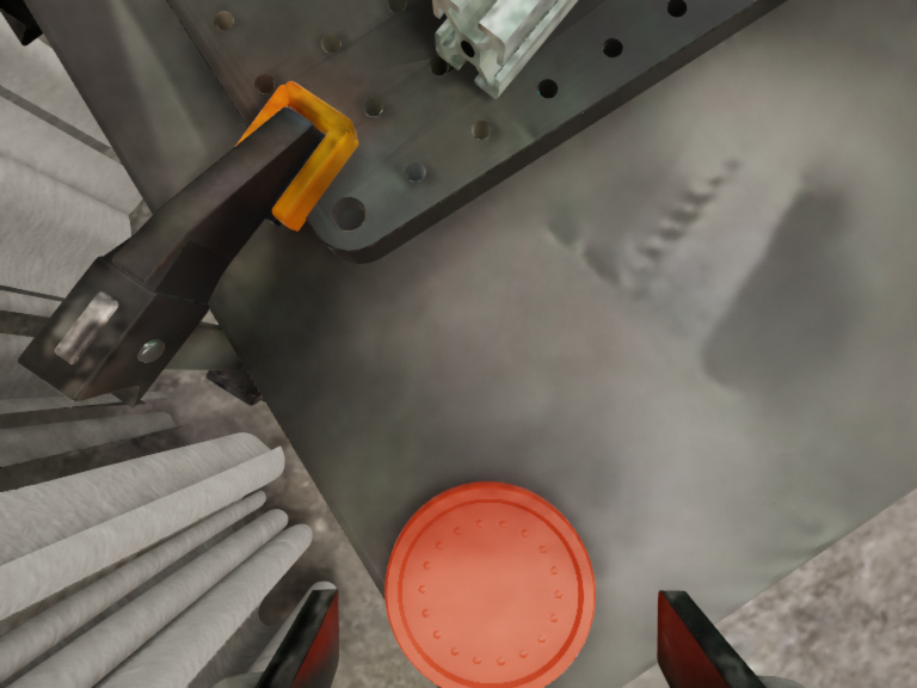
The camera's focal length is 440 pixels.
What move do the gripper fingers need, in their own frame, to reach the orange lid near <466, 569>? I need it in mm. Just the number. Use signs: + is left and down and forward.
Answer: 7, -2, 11
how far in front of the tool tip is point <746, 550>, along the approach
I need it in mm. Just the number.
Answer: 17
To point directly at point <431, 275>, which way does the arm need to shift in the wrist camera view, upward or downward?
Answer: up
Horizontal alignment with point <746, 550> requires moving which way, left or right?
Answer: right
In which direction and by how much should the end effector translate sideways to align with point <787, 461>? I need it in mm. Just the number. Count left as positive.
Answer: -103
